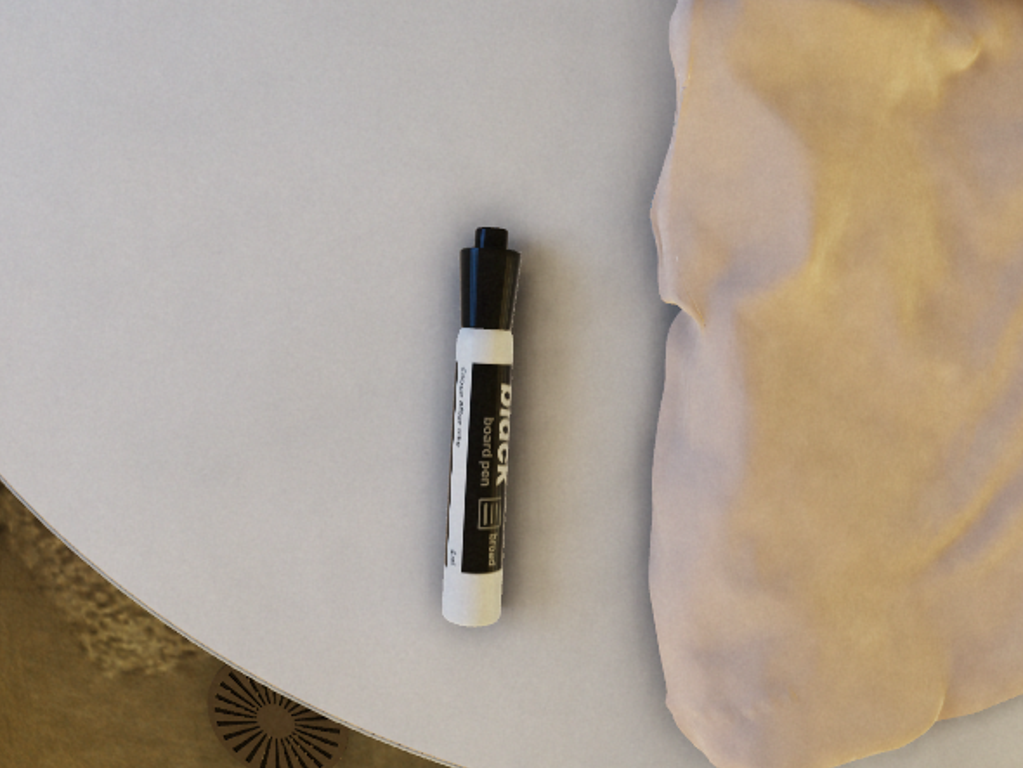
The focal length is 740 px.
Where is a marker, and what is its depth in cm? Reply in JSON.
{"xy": [479, 352], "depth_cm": 21.4}
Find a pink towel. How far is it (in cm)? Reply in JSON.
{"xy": [957, 425], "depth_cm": 23.2}
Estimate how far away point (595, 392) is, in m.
0.233
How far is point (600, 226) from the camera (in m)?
0.233
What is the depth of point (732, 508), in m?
0.204
